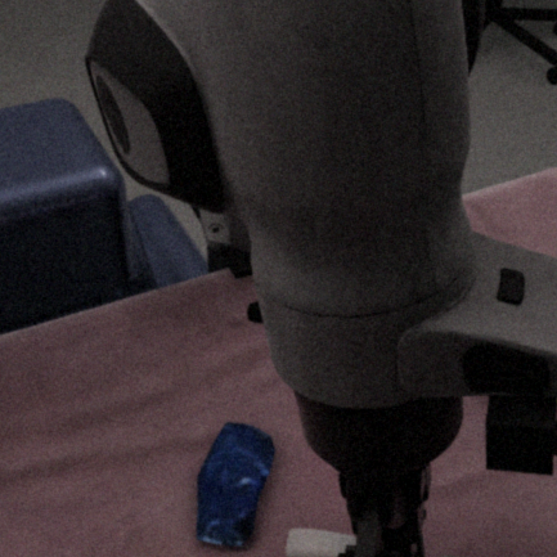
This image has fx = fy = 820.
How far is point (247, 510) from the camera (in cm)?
63.8
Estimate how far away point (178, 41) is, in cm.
28.6
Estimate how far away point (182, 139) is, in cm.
29.4
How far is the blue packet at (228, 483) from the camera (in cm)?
65.8
